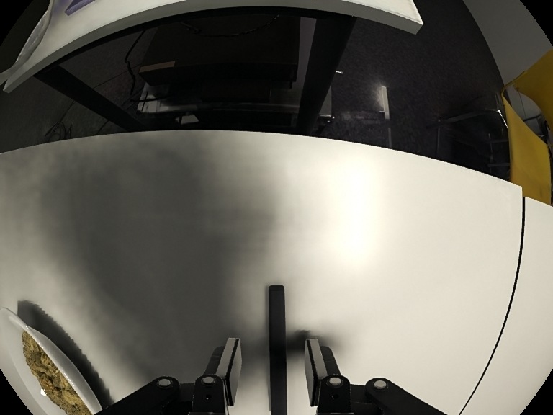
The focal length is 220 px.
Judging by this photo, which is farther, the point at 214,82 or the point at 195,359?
the point at 214,82

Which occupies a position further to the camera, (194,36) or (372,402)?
(194,36)

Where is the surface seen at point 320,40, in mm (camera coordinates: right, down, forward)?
(48, -184, 191)

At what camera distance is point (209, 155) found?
0.128 meters

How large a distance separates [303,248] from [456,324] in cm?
15.4

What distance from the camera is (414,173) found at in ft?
0.416

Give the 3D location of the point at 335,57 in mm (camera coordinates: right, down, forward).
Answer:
(69, -177, 212)

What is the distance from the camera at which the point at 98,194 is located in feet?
0.419

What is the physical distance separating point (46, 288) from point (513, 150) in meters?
1.076

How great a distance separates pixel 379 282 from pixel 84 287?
0.225m

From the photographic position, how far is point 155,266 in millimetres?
126

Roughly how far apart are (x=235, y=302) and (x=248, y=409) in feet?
0.331

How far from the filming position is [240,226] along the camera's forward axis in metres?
0.126

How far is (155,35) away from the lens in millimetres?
495

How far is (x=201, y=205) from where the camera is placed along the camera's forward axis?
0.416ft

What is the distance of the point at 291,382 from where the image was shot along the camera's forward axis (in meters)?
0.122
